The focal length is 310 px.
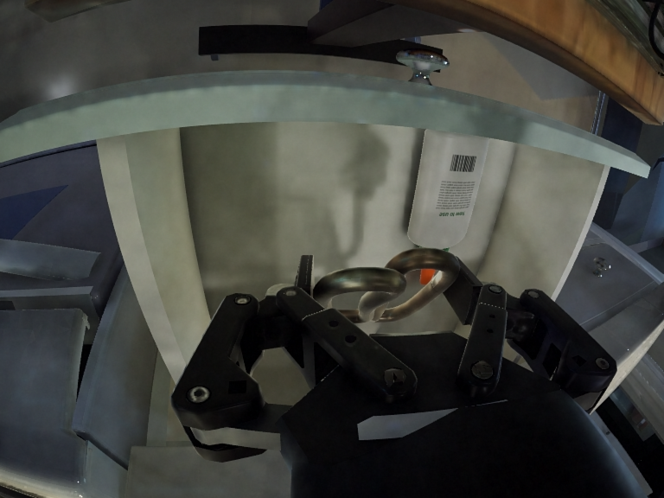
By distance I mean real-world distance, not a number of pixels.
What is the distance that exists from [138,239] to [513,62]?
53.07 inches

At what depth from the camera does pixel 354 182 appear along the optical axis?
227 mm

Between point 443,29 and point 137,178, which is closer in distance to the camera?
point 137,178

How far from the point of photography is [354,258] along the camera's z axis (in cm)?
26.5

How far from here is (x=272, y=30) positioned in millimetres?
568

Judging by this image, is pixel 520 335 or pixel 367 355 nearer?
pixel 367 355

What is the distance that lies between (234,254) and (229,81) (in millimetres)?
175

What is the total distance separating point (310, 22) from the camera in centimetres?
54.2

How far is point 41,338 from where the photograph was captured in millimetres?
120

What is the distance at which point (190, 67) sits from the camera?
2.314 ft

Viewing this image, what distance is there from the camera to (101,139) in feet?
0.275

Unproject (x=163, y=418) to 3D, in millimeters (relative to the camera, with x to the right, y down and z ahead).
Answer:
(-120, 121, 175)

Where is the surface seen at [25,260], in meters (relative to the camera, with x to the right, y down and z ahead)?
(-0.237, 0.009, 0.155)

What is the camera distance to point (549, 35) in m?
0.135

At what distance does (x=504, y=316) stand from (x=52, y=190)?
51.1 cm

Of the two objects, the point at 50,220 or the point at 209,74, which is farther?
the point at 50,220

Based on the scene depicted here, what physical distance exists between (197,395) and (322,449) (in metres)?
0.034

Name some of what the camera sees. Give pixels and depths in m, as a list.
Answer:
- scissors [373, 305]: 0.154 m
